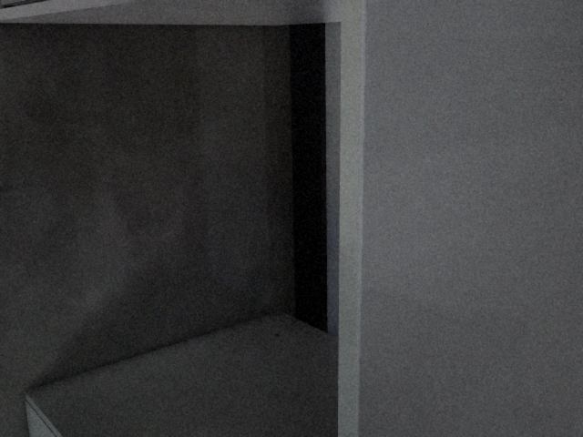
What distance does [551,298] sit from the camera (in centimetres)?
36.9

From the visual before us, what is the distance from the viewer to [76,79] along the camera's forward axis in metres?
0.918

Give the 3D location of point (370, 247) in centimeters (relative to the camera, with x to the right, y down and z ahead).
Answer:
(3.2, 1.2, 27.0)

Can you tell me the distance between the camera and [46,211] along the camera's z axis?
92.7 cm

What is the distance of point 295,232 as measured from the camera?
1.213 metres

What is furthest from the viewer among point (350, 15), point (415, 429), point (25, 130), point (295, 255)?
point (295, 255)

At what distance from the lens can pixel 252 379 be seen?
981 mm

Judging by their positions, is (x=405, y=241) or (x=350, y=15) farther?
(x=405, y=241)

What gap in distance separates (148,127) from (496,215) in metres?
0.758

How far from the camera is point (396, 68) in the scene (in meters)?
0.260

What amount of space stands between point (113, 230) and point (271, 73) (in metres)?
0.371

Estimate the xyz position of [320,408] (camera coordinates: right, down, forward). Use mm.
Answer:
(39, 255, 900)

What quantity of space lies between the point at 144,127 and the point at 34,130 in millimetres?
161

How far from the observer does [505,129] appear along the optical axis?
31.2 centimetres

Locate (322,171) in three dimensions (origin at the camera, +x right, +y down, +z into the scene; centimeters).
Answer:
(5.1, -7.9, 112.8)

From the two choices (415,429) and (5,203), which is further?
(5,203)

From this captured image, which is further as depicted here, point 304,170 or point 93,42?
point 304,170

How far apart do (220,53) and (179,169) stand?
194 mm

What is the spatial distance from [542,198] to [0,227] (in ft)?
2.471

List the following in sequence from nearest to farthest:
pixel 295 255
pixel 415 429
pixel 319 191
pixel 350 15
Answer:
pixel 350 15
pixel 415 429
pixel 319 191
pixel 295 255

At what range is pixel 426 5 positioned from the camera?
0.865 ft

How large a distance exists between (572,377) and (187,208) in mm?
752

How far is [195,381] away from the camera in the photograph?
97.8 cm
